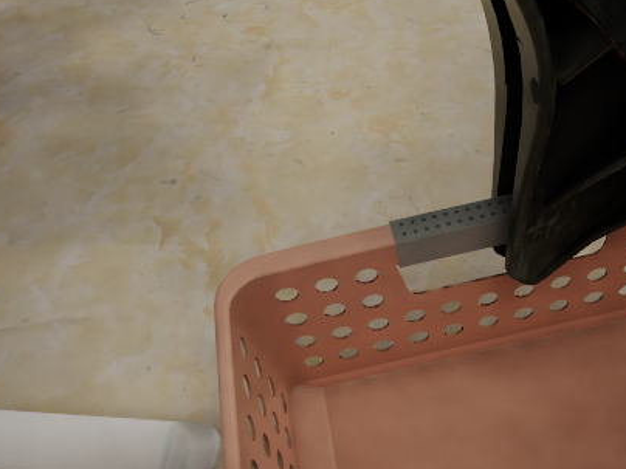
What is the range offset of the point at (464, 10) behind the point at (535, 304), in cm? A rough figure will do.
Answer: 26 centimeters.
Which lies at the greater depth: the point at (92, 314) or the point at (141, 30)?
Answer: The point at (141, 30).
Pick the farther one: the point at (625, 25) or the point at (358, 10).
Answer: The point at (358, 10).
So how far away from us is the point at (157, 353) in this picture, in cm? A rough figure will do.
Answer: 35 centimeters.
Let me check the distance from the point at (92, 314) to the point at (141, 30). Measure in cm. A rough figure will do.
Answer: 29 centimeters.
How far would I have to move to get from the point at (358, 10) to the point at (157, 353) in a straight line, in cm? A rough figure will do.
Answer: 33 centimeters.
